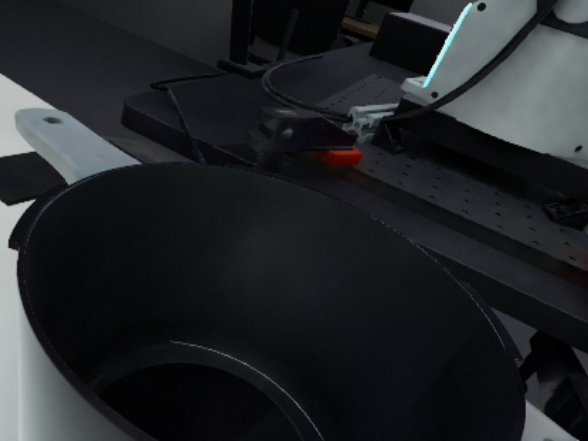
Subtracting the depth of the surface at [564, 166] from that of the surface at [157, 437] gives -26.8 centimeters.
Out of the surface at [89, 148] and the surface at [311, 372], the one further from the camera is the surface at [311, 372].
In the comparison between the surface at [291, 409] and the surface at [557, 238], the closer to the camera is the surface at [291, 409].
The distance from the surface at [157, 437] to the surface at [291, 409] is 5.3 centimeters.
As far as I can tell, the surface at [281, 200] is 16.2 centimeters from the camera.
